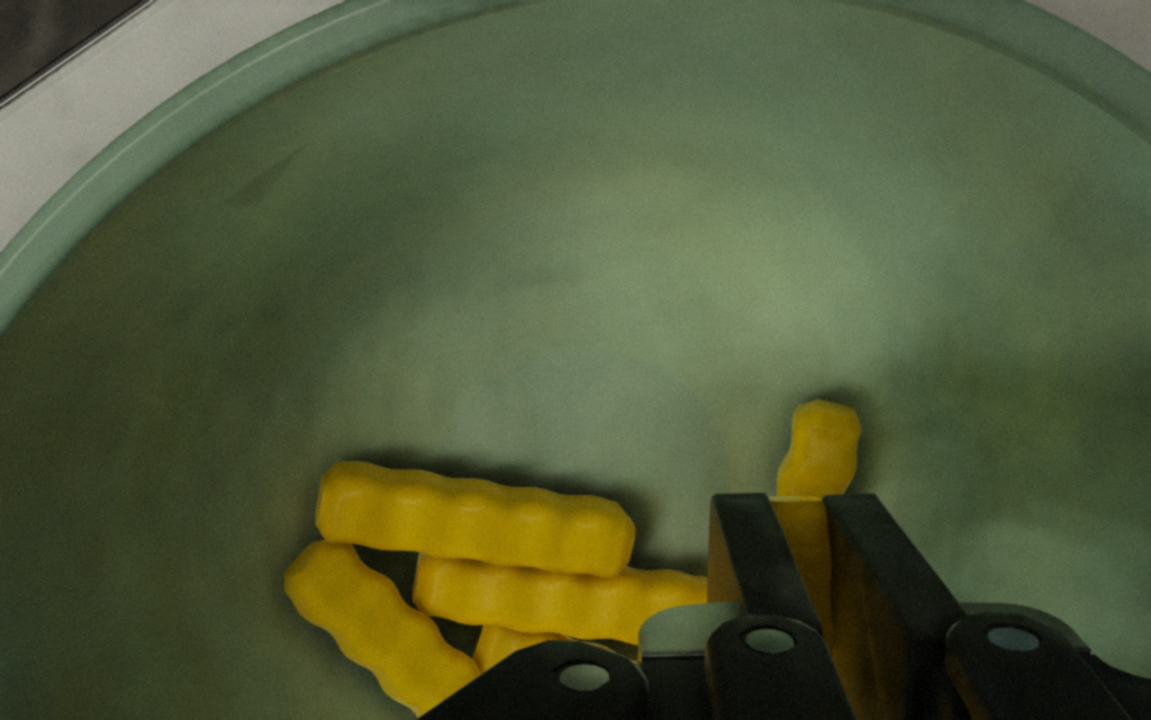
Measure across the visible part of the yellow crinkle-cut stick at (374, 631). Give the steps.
Actual size ≈ 1.2 cm
Edges: (349, 659), (403, 600)
Apparent size = √((403 - 349)² + (659 - 600)²) = 80 px
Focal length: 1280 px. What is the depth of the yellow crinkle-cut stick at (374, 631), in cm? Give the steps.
Depth = focal length × actual size / apparent size = 1280 × 1.2 / 80 = 19.2 cm
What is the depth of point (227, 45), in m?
0.191
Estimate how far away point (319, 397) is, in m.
0.193
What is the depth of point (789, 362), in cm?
20.5
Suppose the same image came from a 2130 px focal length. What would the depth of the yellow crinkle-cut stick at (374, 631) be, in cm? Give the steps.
Depth = focal length × actual size / apparent size = 2130 × 1.2 / 80 = 31.9 cm
